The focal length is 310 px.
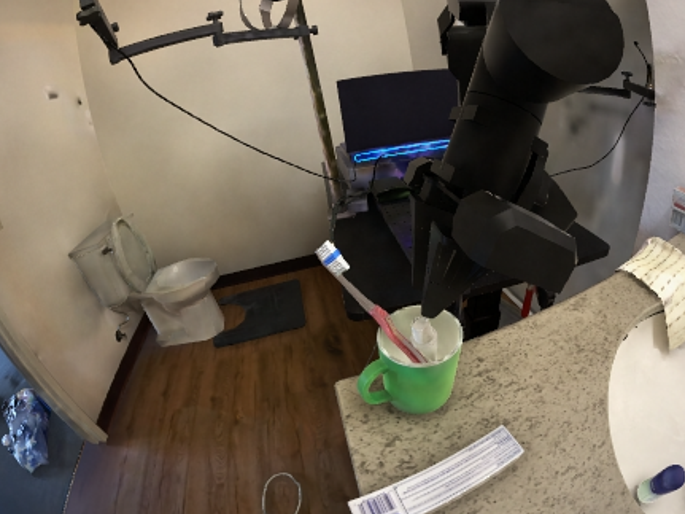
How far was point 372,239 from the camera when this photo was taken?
711 millimetres

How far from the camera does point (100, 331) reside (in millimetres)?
1297

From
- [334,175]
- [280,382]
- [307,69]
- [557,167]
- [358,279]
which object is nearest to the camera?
[358,279]

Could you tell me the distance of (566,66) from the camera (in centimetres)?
7.9

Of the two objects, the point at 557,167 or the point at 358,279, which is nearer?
the point at 358,279

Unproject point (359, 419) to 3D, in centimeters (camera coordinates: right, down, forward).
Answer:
(1.8, 16.3, 28.1)

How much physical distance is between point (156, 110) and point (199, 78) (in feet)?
1.107

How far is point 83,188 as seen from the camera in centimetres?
132.5

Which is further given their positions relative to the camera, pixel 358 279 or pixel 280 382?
pixel 280 382

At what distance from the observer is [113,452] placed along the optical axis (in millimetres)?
978

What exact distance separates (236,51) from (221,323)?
1646mm

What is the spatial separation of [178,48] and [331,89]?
3.265 feet

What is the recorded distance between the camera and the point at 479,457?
0.195 m

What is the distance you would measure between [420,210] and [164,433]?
4.961 feet

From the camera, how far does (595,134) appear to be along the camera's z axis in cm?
77.9

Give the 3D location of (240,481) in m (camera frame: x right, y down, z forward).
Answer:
(-0.379, 0.861, 0.919)

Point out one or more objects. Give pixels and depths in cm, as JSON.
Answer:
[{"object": "toilet mat", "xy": [282, 312], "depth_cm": 180.5}, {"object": "toothpaste box", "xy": [679, 218], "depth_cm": 40.2}, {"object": "toothbrush", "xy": [329, 255], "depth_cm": 25.5}, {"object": "cream patterned towel", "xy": [674, 276], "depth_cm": 28.9}]

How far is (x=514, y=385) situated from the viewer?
0.274 metres
